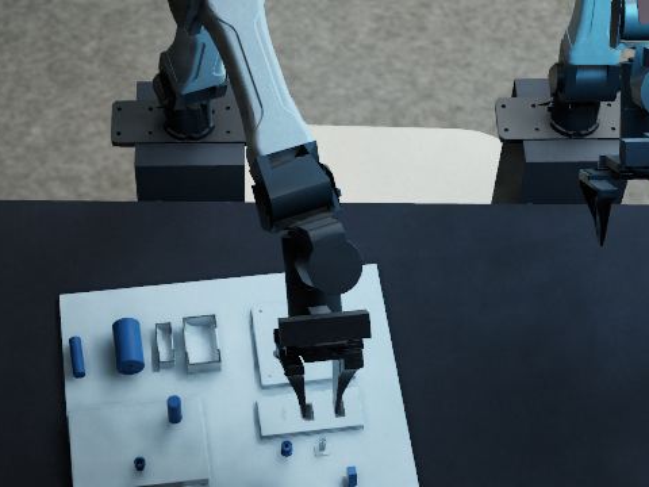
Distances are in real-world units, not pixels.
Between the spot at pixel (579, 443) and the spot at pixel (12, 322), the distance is 2 ft.
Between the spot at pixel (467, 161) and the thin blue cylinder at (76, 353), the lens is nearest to the thin blue cylinder at (76, 353).
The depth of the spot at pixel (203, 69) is 7 ft.
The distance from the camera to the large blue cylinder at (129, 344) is 6 ft.
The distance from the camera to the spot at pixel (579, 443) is 6 ft.
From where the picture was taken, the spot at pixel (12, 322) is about 7 ft away.
